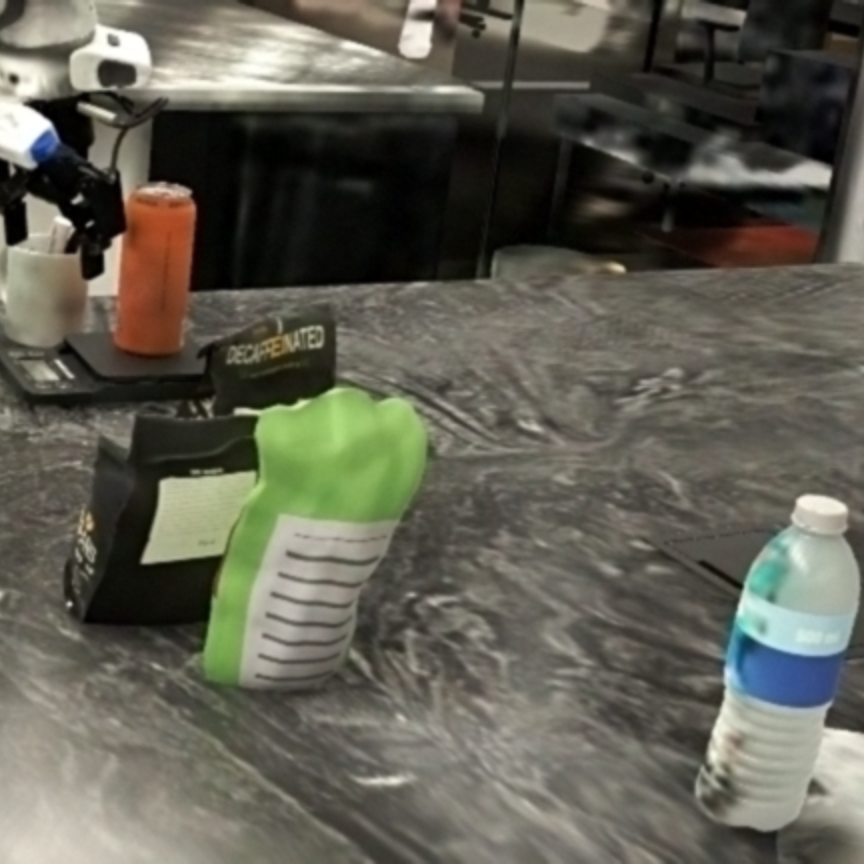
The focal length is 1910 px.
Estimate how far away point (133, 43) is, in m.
1.57
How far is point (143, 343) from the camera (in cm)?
178.2
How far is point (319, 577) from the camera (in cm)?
121.4
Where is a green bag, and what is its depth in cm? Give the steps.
Pixel: (361, 483)
Endpoints: (274, 689), (356, 390)
Apparent span = √((356 − 274)² + (689 − 390)²) = 310 px
Physical span ≈ 20.5 cm
Depth = focal length × physical span / apparent span = 1910 × 20.5 / 310 = 126.3 cm
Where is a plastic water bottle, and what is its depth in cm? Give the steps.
Pixel: (737, 785)
Endpoints: (741, 825), (817, 534)
Apparent span = √((817 − 741)² + (825 − 534)²) = 301 px
Physical span ≈ 18.3 cm
Depth = focal length × physical span / apparent span = 1910 × 18.3 / 301 = 116.1 cm
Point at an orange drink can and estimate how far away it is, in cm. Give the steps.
Pixel: (165, 283)
Endpoints: (148, 359), (162, 182)
Apparent span = √((162 − 148)² + (359 − 182)²) = 178 px
Physical span ≈ 16.7 cm
Depth = focal length × physical span / apparent span = 1910 × 16.7 / 178 = 179.2 cm
